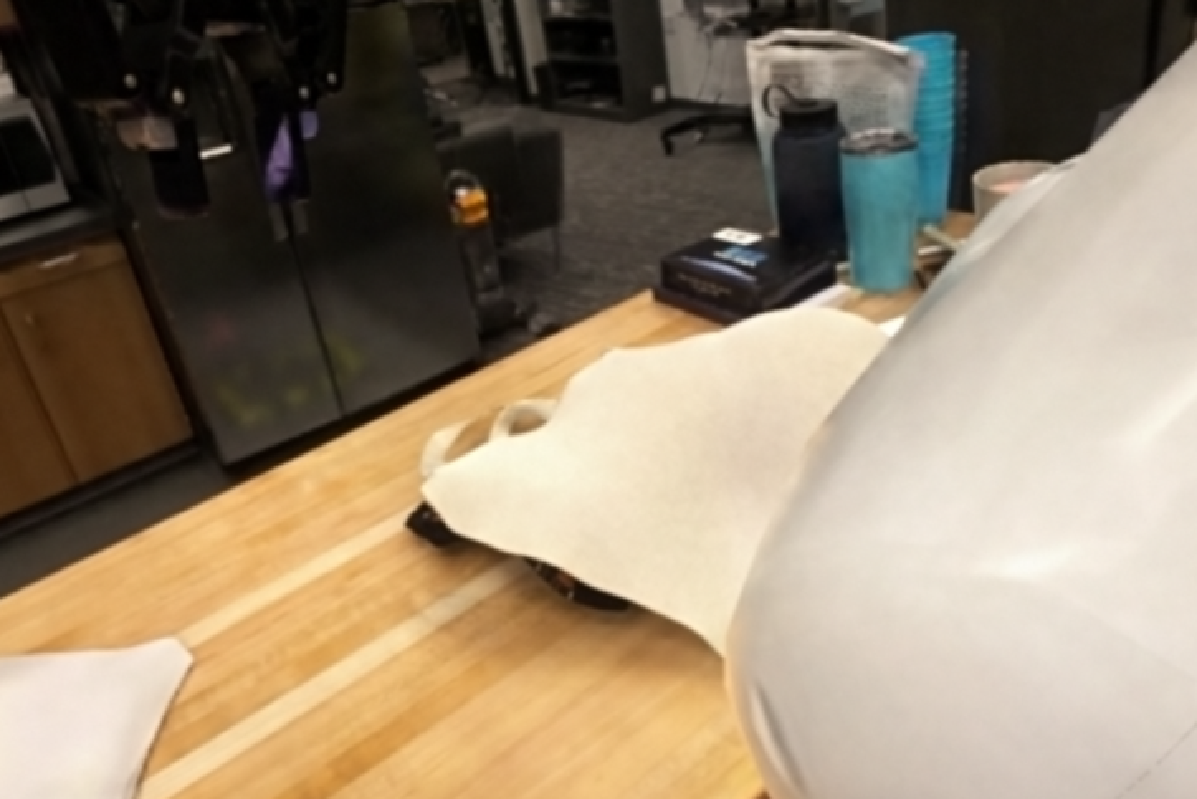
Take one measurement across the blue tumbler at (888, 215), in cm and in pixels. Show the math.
Actual size ≈ 7.9 cm
Opposite edges: (844, 215), (915, 215)
Size in the image = 915 − 844 = 71 px
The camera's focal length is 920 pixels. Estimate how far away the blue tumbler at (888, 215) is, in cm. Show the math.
Depth = focal length × actual size / size in the image = 920 × 7.9 / 71 = 102.4 cm
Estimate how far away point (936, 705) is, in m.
0.127
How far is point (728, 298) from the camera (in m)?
1.058
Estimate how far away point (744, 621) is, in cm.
16.0
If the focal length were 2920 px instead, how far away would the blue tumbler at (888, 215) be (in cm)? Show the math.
Depth = focal length × actual size / size in the image = 2920 × 7.9 / 71 = 324.9 cm
